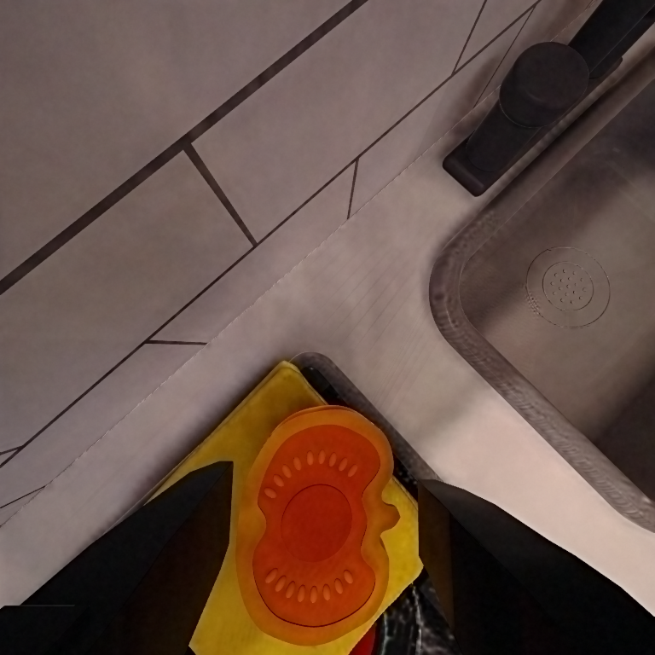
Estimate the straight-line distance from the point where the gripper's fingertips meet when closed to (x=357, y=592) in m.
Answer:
0.025

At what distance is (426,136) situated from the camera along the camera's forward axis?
0.104m

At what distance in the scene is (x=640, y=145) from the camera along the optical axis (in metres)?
0.158

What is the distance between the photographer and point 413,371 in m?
0.104

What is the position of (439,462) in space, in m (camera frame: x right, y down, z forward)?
(0.054, 0.065, 0.100)

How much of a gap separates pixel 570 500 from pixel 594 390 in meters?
0.107

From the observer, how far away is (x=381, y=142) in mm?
79

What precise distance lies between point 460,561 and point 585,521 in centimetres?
11.8

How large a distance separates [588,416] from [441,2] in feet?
0.771

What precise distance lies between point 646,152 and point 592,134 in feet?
0.380

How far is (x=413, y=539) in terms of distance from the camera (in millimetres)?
85

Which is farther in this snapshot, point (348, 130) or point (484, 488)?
point (484, 488)

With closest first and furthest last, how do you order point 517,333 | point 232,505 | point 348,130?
point 348,130
point 232,505
point 517,333

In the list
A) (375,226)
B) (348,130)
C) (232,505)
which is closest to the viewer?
(348,130)

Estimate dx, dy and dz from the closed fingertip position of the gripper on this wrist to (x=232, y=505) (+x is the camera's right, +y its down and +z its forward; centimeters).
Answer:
(-4.0, 2.3, 2.6)

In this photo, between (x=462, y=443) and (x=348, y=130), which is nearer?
(x=348, y=130)

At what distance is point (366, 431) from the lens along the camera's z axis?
0.208 feet

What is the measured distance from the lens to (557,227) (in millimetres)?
168

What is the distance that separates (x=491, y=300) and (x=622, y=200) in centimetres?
14.0

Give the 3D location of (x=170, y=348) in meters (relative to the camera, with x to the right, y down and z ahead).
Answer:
(-0.063, 0.008, 0.084)

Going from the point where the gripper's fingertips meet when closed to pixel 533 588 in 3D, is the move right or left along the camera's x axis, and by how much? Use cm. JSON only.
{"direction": "right", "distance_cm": 2.8}

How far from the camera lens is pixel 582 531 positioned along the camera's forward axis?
97mm

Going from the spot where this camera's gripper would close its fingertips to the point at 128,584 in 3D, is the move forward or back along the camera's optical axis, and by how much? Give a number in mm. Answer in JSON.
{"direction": "back", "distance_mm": 32}

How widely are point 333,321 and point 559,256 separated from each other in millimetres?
198

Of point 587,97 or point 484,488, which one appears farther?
point 587,97

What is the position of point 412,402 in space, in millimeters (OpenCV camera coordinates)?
(42, 37, 103)

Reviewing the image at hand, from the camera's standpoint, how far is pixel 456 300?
0.330ft
